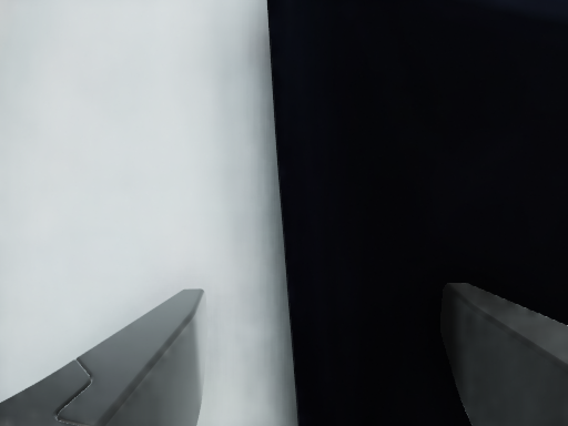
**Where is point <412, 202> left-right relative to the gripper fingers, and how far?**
I need to move sideways to line up with point <412, 202>, and the move is 2.0 centimeters to the right.

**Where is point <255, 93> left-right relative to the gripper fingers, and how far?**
I need to move sideways to line up with point <255, 93>, and the move is 1.3 centimeters to the left.

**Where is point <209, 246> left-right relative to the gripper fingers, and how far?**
I need to move sideways to line up with point <209, 246>, and the move is 2.4 centimeters to the left.

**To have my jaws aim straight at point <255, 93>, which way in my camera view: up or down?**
Judging by the wrist camera, the tool tip reaches alignment with point <255, 93> by moving up.

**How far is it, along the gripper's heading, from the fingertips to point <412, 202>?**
Ignoring sideways offset, point <412, 202> is ahead of the fingertips along the approach axis by 1.8 centimeters.

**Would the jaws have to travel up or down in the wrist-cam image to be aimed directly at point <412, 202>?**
In the camera picture, the jaws need to travel toward point <412, 202> by going up.

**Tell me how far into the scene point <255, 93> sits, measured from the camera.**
Point <255, 93> has a depth from the camera of 13.5 centimeters.

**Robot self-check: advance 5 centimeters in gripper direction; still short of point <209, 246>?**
No

